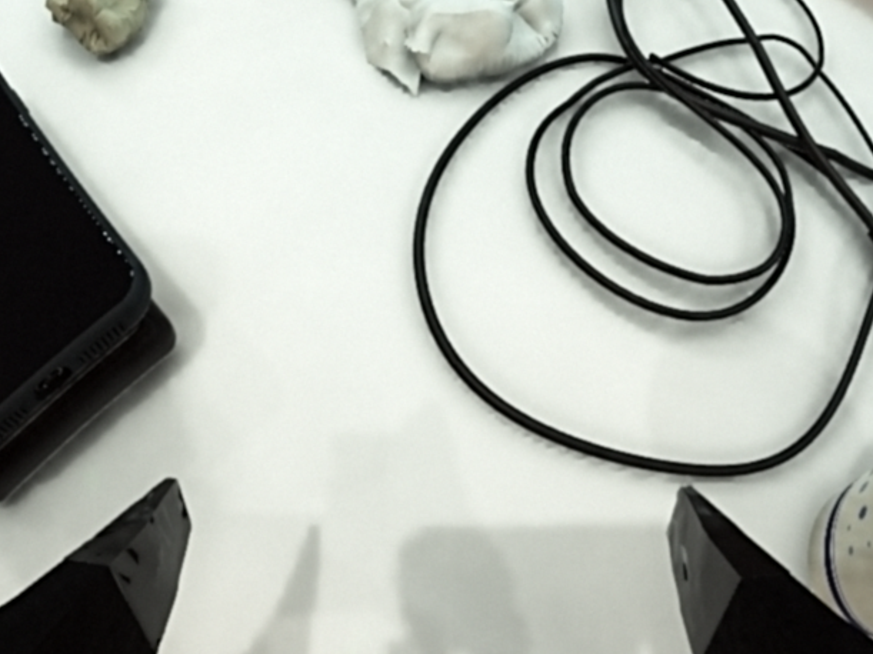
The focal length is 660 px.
Your fingertips get to the black power adapter cord at [786, 232] if you move the hand 13 cm to the right, 1 cm up and 13 cm forward.
For the fingertips to be even with the spot at pixel [822, 103], the arm must advance 22 cm.
In its own frame, the gripper should go toward the spot at pixel [822, 103] by 19 cm to the right and 4 cm up.
